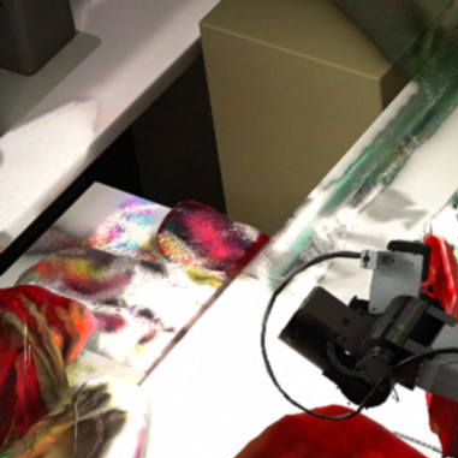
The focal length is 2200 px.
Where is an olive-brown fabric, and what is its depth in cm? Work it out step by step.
Location: (54, 404)
Endpoints: (15, 383), (68, 379)
Size in the image = √((68 - 15)² + (383 - 379)²) = 53 px
Real size ≈ 6.9 cm
Depth = focal length · real size / size in the image = 2200 · 6.9 / 53 = 286.4 cm
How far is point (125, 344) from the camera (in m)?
2.948
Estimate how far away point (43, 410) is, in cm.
282.6
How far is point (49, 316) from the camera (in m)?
2.920
